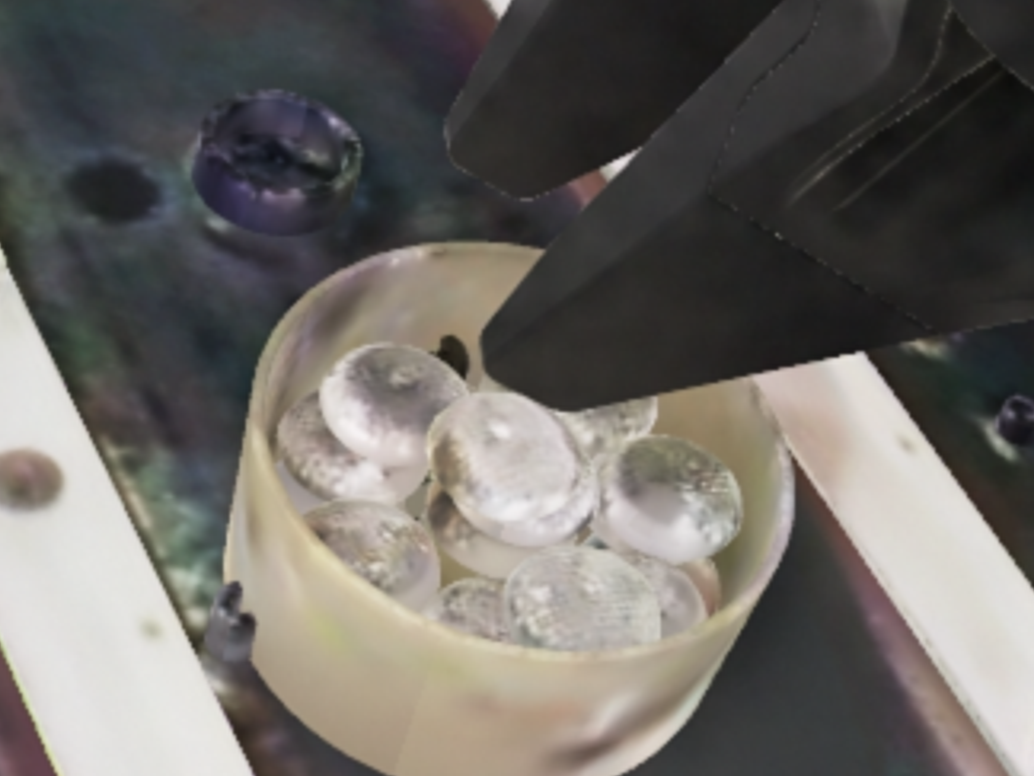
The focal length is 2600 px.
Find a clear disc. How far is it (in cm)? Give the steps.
Pixel: (652, 490)
Edges: (599, 498), (739, 498)
Size in pixels = 739 - 599 = 140 px
Real size ≈ 1.5 cm
Distance = focal length · real size / size in pixels = 2600 · 1.5 / 140 = 27.9 cm
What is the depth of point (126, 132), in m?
0.304
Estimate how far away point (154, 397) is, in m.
0.277
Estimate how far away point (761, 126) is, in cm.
19.6
